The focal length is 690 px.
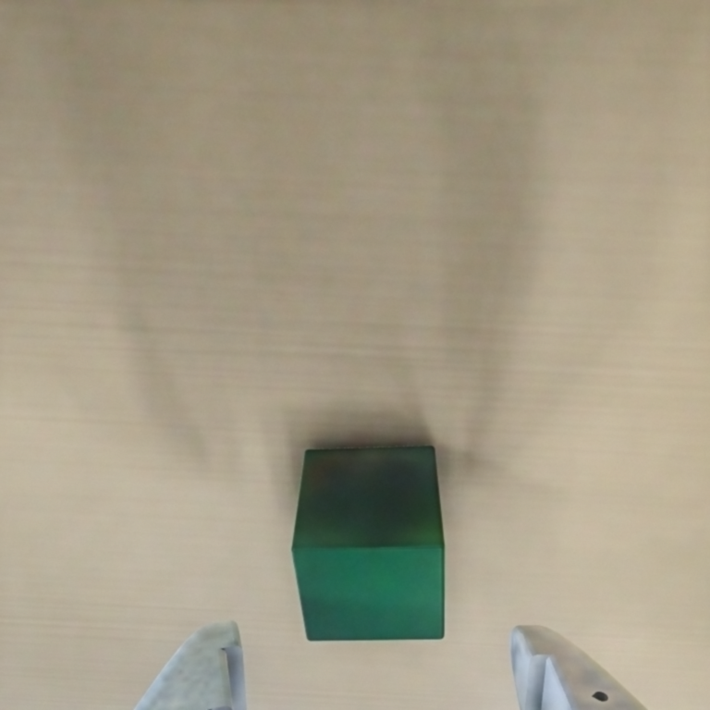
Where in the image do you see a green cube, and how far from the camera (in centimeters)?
[388,539], 9.1 centimeters

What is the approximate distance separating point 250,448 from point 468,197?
0.05 metres

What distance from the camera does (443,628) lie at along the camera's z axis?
0.10 m

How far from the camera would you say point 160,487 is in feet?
0.38

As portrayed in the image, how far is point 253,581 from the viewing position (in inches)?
5.01

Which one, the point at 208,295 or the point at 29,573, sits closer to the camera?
the point at 208,295

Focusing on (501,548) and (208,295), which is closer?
(208,295)

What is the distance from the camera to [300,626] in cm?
13.4

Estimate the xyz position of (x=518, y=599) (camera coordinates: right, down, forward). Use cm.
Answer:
(3.0, 4.5, 12.8)

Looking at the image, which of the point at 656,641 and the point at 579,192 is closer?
the point at 579,192

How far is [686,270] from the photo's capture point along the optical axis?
9.0cm

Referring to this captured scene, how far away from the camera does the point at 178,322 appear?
0.318ft

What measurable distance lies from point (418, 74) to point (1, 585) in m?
0.12

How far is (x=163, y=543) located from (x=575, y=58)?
9.9cm

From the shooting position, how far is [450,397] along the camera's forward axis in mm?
103

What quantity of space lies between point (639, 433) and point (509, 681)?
2.66 inches

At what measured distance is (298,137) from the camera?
82 millimetres

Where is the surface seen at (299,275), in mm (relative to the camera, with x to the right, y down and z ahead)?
(-7, -11, 92)
